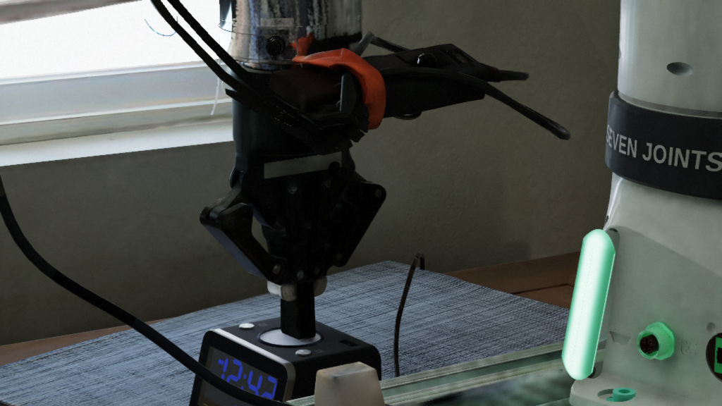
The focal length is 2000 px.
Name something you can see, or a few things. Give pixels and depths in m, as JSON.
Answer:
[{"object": "power cord", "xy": [419, 254], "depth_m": 1.591}]

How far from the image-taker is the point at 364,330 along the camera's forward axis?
4.922ft

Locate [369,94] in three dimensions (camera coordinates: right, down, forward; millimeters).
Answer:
(5, -62, 1135)

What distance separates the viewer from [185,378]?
1.39 meters

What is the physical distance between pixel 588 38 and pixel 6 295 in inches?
22.83

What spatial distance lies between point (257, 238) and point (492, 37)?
0.28 metres

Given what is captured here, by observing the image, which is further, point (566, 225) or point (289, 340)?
point (566, 225)

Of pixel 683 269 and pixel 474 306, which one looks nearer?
pixel 683 269

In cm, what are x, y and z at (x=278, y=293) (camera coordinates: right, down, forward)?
(-5.1, 5.7, 124.9)

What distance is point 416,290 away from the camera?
1.60m

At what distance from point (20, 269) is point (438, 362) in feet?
1.13

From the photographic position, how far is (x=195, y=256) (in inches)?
64.01

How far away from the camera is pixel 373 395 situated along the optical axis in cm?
78.4

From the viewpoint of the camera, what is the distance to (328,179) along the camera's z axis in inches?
48.82

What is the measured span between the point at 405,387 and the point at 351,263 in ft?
2.45

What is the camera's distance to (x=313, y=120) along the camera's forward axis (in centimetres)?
108.2

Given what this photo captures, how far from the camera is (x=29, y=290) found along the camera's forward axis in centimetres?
155.4

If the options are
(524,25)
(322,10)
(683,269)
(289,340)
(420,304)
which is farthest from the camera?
(524,25)
